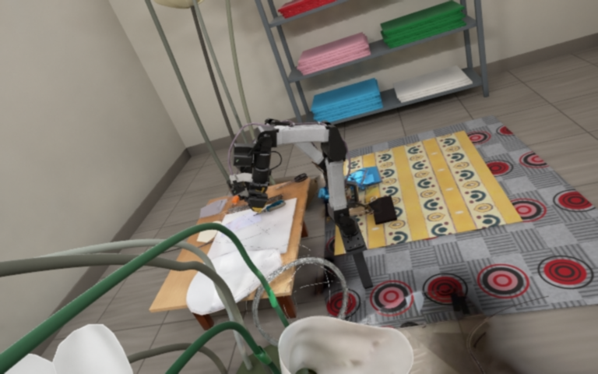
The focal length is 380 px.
Operator: What is the range offset of the white paper located at 238,224 behind the grey wire coil located at 333,266? In m, please. Tell me briefly.
Robot: Around 0.43 m, I think.
Operator: What is the range offset of point 487,234 behind the curved green tube located at 120,275? In m, please. Tell me briefly.
Robot: Around 1.04 m, I think.
Operator: What is the range offset of point 246,48 behind point 390,196? In m, please. Tell me briefly.
Robot: Around 1.15 m, I think.
